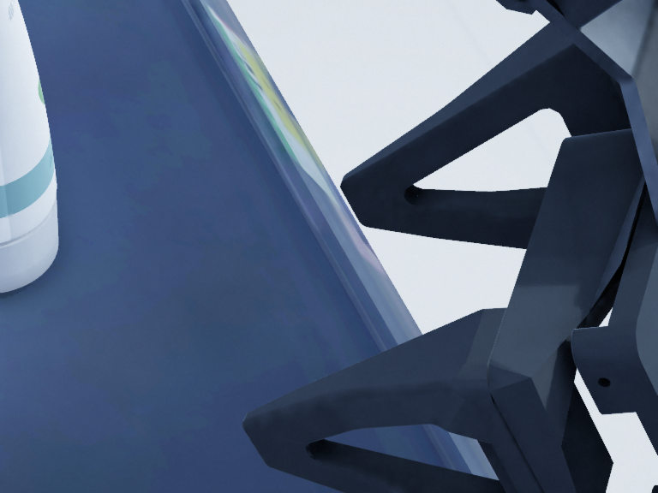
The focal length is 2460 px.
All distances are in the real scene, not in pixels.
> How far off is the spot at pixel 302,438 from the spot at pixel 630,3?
11.7cm
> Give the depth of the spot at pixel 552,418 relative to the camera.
46.1cm
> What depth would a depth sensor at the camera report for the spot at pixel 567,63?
52.9cm
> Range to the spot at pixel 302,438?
51.4cm
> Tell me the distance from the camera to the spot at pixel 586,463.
48.2cm
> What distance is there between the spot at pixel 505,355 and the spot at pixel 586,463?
3.5cm
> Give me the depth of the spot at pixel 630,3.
46.6cm
